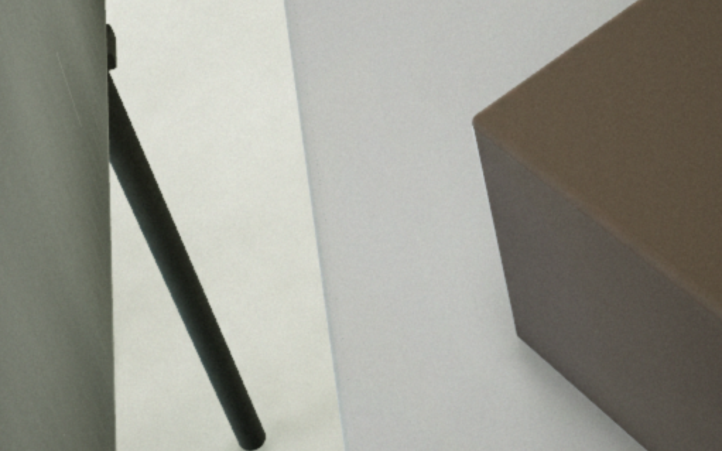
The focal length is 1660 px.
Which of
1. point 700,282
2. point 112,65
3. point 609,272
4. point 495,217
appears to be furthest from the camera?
point 112,65

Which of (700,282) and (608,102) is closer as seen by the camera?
(700,282)

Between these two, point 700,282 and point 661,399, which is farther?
point 661,399

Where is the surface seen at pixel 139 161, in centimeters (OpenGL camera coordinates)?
(-13.7, 3.9, -101.8)

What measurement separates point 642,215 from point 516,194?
0.113ft

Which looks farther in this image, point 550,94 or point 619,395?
point 619,395

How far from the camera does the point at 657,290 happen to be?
305mm

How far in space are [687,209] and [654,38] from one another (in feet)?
0.150

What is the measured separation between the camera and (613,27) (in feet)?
1.114

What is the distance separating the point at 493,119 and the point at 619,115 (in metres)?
0.025

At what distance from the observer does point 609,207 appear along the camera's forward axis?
1.015ft

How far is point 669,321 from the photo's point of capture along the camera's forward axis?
30.9cm

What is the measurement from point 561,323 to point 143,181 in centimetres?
69.9

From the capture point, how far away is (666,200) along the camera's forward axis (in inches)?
12.12

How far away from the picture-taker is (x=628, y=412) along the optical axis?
0.354 meters

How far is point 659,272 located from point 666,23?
63 mm

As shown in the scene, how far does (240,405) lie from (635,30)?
90.5 cm

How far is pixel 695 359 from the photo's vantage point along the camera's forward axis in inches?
12.16

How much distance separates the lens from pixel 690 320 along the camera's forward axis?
0.301 meters

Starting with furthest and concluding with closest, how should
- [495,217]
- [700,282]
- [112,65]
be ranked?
[112,65] → [495,217] → [700,282]

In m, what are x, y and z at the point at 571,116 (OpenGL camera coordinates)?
(0.041, 0.021, -0.326)

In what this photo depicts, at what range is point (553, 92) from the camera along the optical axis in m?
0.331

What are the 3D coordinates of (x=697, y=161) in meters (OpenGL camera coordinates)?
(0.063, 0.012, -0.312)
